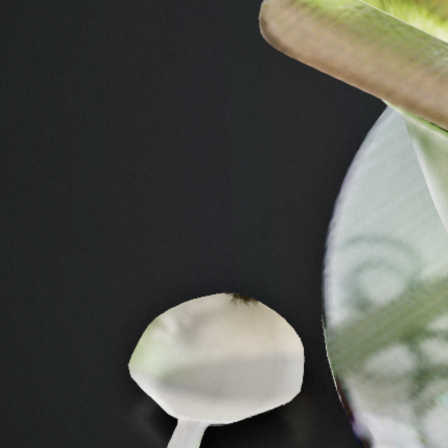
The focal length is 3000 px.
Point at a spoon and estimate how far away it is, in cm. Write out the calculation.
Location: (198, 362)
Edges: (149, 395), (290, 325)
Span in pixels = sqrt((290 - 149)^2 + (395 - 325)^2) = 157 px
Physical span: about 3.0 cm
Distance from the camera = focal length * physical span / span in pixels = 3000 * 3.0 / 157 = 57.3 cm
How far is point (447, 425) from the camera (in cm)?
54.4
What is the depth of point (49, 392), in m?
0.578
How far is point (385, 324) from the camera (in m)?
0.557
